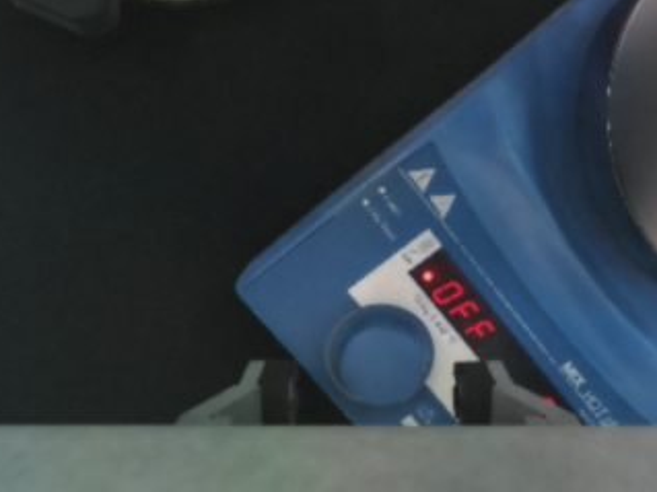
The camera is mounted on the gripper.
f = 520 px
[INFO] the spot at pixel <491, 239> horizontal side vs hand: Right
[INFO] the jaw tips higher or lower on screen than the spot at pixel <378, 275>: Lower
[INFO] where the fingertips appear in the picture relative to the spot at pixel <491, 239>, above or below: Below
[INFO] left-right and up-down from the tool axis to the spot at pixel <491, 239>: 44 mm to the right, 38 mm up
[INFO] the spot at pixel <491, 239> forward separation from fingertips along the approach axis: 34 mm
